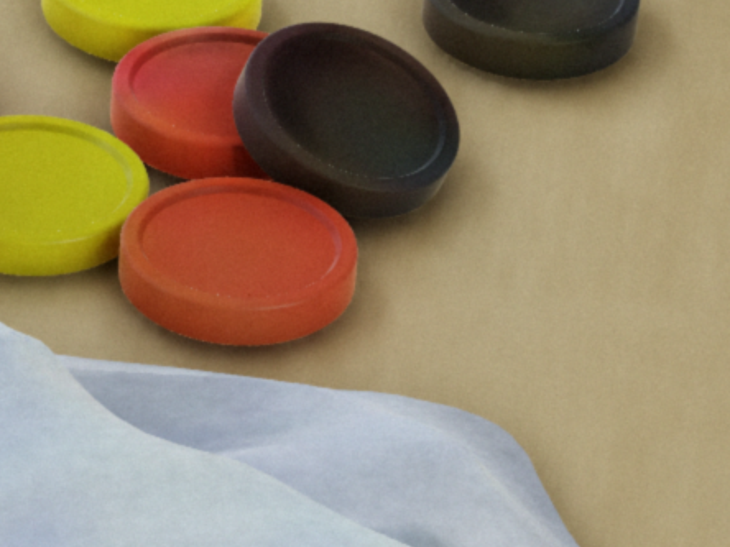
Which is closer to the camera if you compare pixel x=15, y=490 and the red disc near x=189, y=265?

Pixel x=15, y=490.

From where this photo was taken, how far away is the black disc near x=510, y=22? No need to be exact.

76 cm.

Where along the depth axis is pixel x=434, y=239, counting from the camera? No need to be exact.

72 cm.

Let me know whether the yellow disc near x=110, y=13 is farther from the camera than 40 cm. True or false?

True.

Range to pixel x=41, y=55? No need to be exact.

75 cm.

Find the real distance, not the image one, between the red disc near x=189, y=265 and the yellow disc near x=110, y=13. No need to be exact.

6 cm.

